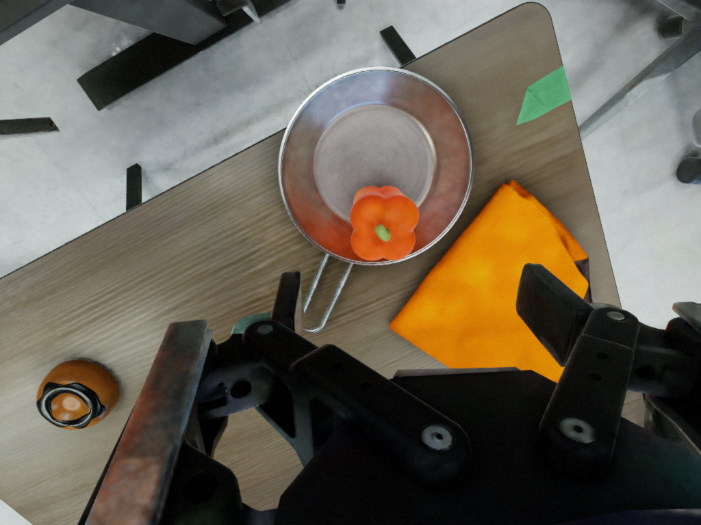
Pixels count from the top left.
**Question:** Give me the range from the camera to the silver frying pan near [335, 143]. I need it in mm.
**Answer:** 295

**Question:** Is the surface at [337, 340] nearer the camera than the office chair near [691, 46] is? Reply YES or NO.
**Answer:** YES

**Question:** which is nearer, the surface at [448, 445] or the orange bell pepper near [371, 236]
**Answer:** surface at [448, 445]

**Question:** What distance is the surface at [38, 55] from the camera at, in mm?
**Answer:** 874

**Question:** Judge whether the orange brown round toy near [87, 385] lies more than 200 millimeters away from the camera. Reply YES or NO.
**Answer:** YES

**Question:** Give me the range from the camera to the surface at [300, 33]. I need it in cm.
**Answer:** 87.2

